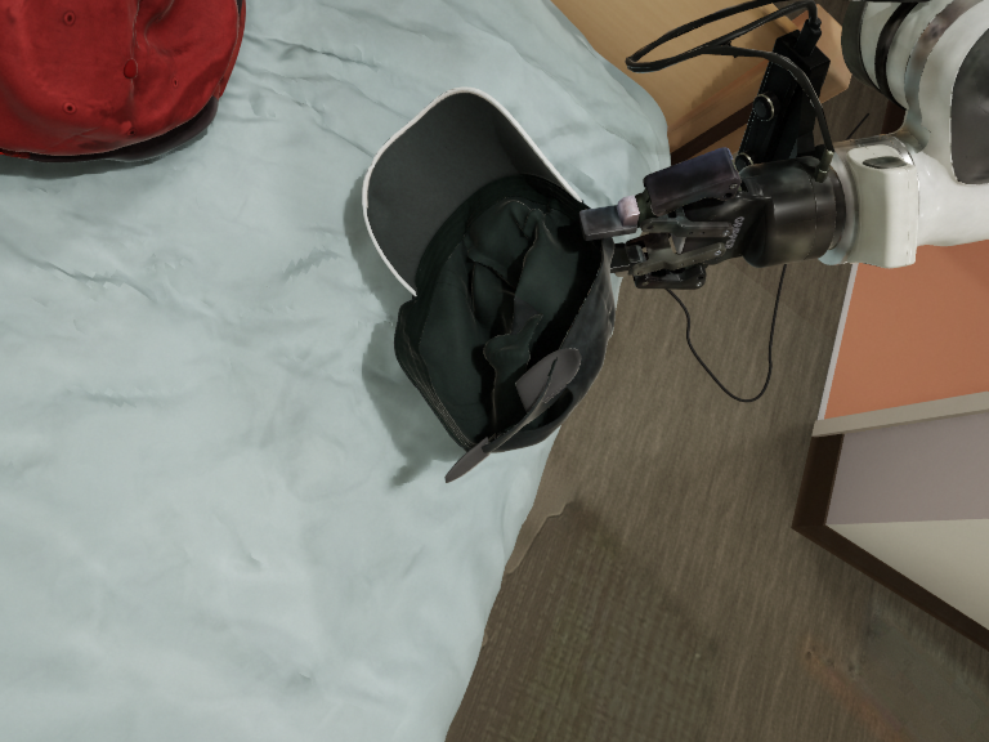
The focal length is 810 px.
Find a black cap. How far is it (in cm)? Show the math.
Pixel: (466, 260)
Endpoints: (427, 105), (556, 428)
Span in the image = √((556 - 427)² + (428 - 105)²) = 348 px
Real span ≈ 26.8 cm
Depth = focal length × real span / span in the image = 810 × 26.8 / 348 = 62.4 cm
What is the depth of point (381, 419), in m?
0.684
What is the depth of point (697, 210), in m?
0.566
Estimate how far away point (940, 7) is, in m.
0.530
